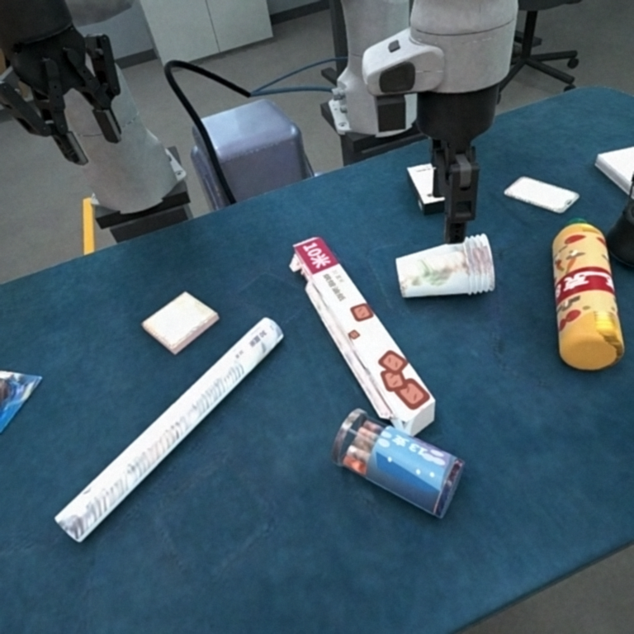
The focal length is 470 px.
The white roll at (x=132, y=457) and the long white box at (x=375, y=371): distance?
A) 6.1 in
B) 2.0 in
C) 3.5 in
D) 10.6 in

D

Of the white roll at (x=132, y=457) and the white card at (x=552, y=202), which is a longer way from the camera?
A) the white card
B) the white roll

A

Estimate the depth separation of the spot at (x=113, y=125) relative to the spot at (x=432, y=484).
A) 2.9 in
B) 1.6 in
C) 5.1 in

C

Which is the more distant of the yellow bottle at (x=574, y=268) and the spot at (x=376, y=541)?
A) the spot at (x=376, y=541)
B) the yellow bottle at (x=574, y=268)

B

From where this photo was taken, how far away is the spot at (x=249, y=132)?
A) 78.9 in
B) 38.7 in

B

